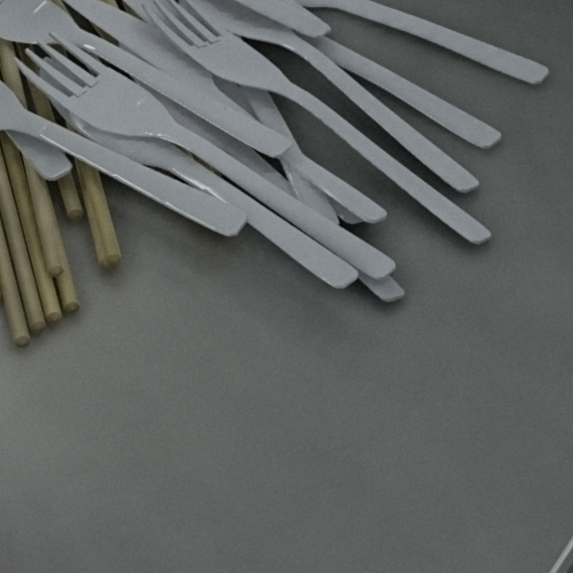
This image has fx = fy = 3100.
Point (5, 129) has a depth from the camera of 108.9 centimeters.
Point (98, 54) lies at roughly 110.6 centimeters from the camera.
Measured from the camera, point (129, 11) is 114.3 centimeters away.
